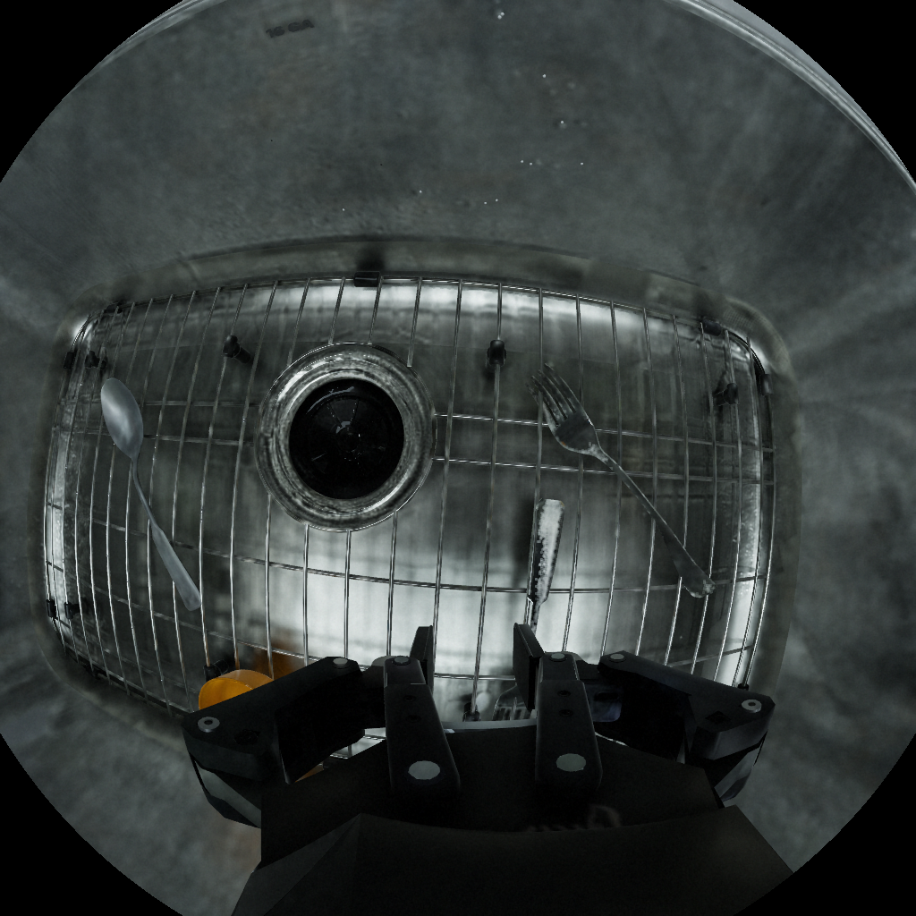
For a straight-on approach to the sink grid at [496, 357], what lateral and vertical repositioning does the gripper need first?
=> Right: 1.6 cm; up: 14.9 cm
Give me the in-plane correction for aiming the gripper at point [643, 582].
=> Right: 12.6 cm; up: 0.1 cm
Forward distance along the tool axis, fingertips to the fork at [546, 563]?
=> ~5.8 cm
